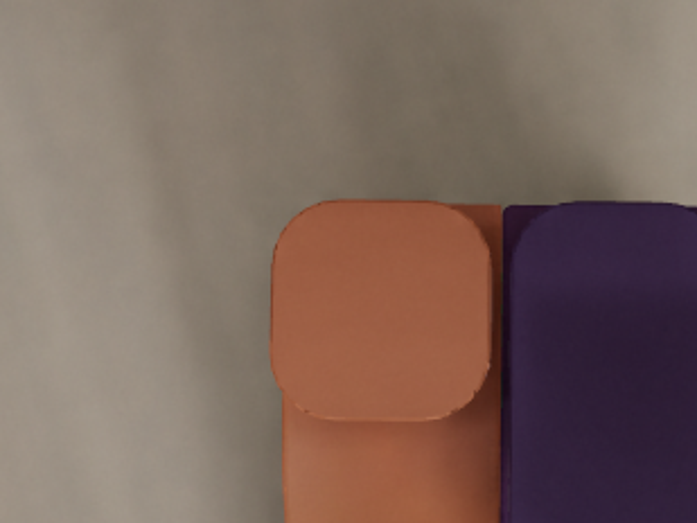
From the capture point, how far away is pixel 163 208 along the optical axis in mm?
300

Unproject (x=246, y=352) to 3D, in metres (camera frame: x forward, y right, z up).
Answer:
(0.296, -0.020, -0.018)

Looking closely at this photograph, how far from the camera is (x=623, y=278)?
0.634 ft

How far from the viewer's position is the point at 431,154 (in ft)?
0.966

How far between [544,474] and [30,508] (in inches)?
5.46

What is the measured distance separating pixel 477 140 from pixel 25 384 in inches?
3.96

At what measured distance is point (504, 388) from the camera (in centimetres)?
21.3

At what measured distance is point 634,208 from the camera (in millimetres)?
193

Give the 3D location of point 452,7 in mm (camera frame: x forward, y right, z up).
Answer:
(295, 21, 51)

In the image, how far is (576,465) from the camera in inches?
7.59

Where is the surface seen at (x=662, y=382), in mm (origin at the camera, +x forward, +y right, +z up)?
(192, 41, -16)

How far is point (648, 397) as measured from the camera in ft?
0.630

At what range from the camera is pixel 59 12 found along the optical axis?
304 millimetres

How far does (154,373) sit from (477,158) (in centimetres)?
7.6

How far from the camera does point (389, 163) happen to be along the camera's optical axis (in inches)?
11.63

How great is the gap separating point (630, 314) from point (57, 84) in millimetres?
152
